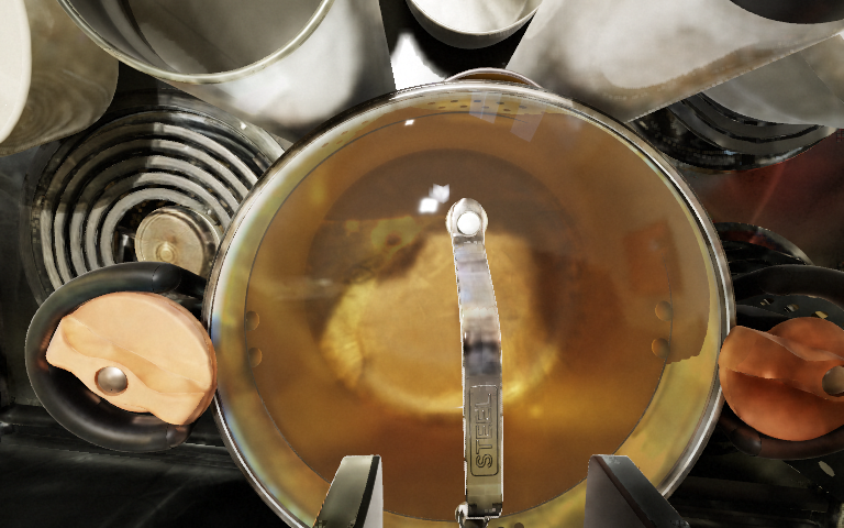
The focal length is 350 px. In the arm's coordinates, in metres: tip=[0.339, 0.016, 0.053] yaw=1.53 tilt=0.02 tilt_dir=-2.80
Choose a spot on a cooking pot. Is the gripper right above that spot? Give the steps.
Cooking pot: pixel (110, 327)
Going straight down, the gripper lands at: (464, 406)
Offset right in the image ≈ -0.136 m
Offset up in the image ≈ 0.011 m
Image right, in the arm's axes = (cos(yaw), sin(yaw)) = (cos(1.53), sin(1.53)) = (0.041, 0.999)
Image up, in the arm's axes = (-sin(yaw), cos(yaw)) = (-0.999, 0.041)
Move = offset right × image right + offset up × image up = -0.136 × (0.041, 0.999) + 0.011 × (-0.999, 0.041) = (-0.017, -0.135) m
Target = tip + move = (0.339, 0.016) + (-0.017, -0.135) = (0.322, -0.119) m
Distance to move = √((-0.017)² + (-0.135)²) = 0.136 m
Lined up (within 0.02 m)? 0.136 ≥ 0.02, so no
